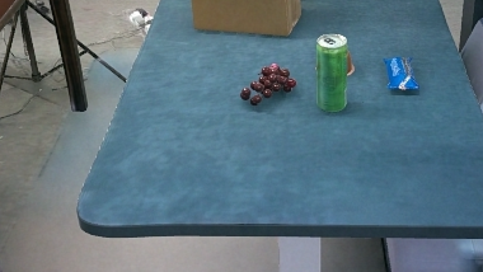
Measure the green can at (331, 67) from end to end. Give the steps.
True span ≈ 15.2 cm
Edge pixels: (331, 34), (331, 113)
Span in pixels = 113 − 34 = 79 px
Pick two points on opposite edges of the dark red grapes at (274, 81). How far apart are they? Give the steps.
True span ≈ 7.2 cm
Edge pixels: (261, 72), (288, 92)
Span in pixels = √((288 − 261)² + (92 − 72)²) = 34 px
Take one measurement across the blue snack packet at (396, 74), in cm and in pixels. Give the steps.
True span ≈ 5.0 cm
Edge pixels: (387, 76), (412, 71)
Span in pixels = √((412 − 387)² + (76 − 71)²) = 25 px
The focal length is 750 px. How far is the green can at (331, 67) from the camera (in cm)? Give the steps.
Depth = focal length × true span / span in pixels = 750 × 15.2 / 79 = 144.3 cm
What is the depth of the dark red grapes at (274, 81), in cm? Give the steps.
Depth = focal length × true span / span in pixels = 750 × 7.2 / 34 = 158.8 cm
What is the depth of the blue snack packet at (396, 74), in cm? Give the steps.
Depth = focal length × true span / span in pixels = 750 × 5.0 / 25 = 150.0 cm
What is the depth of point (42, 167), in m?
2.632
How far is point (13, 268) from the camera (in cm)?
219.9
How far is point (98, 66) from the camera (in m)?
3.252
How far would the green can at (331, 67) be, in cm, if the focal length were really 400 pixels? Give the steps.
Depth = focal length × true span / span in pixels = 400 × 15.2 / 79 = 77.0 cm
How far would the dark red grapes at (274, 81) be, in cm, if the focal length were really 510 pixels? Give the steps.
Depth = focal length × true span / span in pixels = 510 × 7.2 / 34 = 108.0 cm
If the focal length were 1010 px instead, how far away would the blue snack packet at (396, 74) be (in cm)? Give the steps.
Depth = focal length × true span / span in pixels = 1010 × 5.0 / 25 = 202.0 cm
